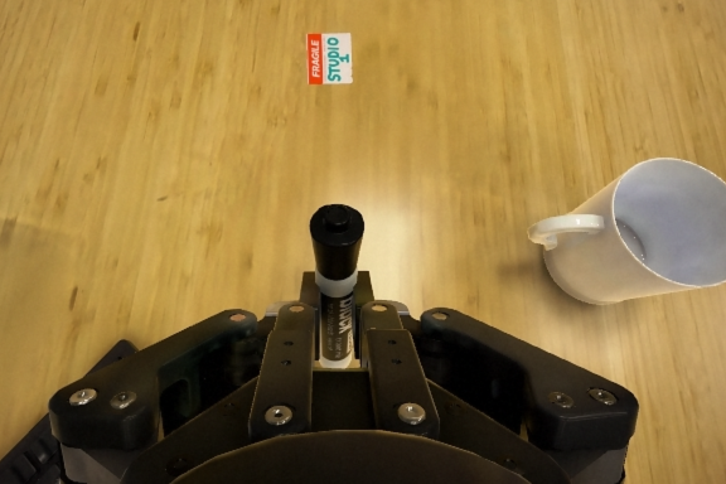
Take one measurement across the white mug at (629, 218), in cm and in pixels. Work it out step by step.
Real span ≈ 7.2 cm
Opposite edges: (622, 173), (643, 297)
Span in the image = √((643 − 622)² + (297 − 173)²) = 126 px
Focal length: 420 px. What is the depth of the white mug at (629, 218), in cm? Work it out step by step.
Depth = focal length × real span / span in the image = 420 × 7.2 / 126 = 24.0 cm
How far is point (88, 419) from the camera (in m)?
0.088
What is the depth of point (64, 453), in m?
0.092
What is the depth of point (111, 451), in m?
0.090
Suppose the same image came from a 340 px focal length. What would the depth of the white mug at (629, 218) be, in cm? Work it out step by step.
Depth = focal length × real span / span in the image = 340 × 7.2 / 126 = 19.4 cm
